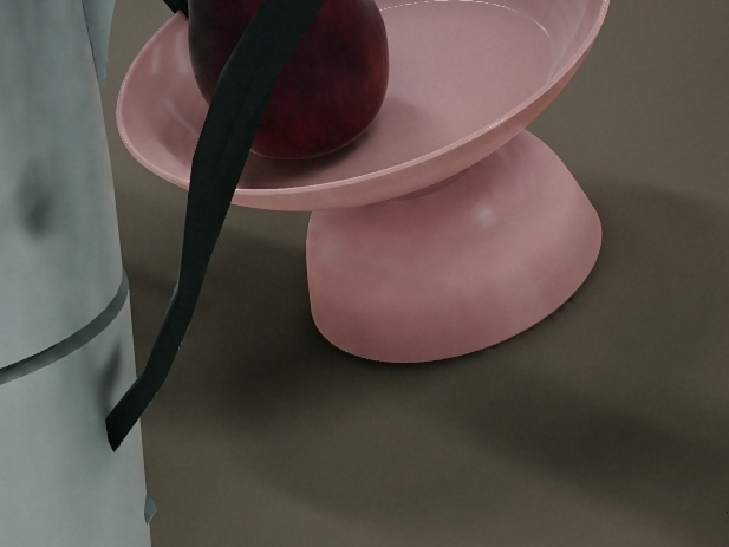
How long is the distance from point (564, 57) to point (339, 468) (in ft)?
0.59

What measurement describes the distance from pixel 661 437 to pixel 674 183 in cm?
16.0

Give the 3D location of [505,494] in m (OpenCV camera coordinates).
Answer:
(0.050, 0.079, 1.106)

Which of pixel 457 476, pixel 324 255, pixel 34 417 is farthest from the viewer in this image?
pixel 324 255

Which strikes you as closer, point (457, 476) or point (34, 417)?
point (34, 417)

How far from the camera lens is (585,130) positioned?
1285mm

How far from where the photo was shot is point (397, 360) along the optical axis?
118.8 centimetres

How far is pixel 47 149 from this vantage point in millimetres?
503

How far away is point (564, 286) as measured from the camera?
1187mm

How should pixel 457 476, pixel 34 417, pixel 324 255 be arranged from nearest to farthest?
pixel 34 417
pixel 457 476
pixel 324 255

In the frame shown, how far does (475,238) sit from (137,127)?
0.457 ft

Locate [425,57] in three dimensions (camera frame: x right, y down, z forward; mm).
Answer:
(24, -85, 1218)

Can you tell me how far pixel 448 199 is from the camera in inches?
46.32

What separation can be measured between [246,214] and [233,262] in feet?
0.11

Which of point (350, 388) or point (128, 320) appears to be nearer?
point (128, 320)

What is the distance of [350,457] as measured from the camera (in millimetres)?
1152

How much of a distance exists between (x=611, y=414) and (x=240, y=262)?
0.721 feet

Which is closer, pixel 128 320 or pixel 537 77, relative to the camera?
pixel 128 320

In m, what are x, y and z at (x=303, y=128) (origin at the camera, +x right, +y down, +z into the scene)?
(-0.023, -0.054, 1.153)

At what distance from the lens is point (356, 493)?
1.13 m

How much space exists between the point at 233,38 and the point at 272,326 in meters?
0.15

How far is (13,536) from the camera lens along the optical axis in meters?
0.51

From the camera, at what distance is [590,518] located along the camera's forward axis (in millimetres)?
1081
